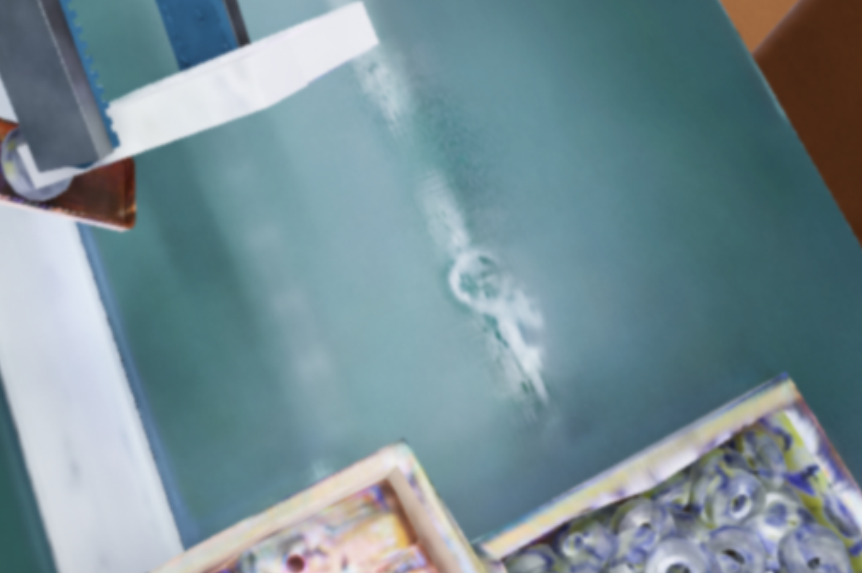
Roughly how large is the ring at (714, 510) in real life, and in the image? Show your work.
Physical span ~ 2.2 cm
Edge pixels: (706, 516), (759, 480)
Apparent span = sqrt((759 - 706)**2 + (516 - 480)**2) = 64 px
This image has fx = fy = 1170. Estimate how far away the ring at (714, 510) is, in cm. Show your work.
Distance = focal length * physical span / apparent span = 1170 * 2.2 / 64 = 40.2 cm
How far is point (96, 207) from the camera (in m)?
0.35
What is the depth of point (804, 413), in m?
0.40
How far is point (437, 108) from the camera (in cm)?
49.2
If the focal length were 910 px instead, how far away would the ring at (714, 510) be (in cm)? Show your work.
Distance = focal length * physical span / apparent span = 910 * 2.2 / 64 = 31.3 cm
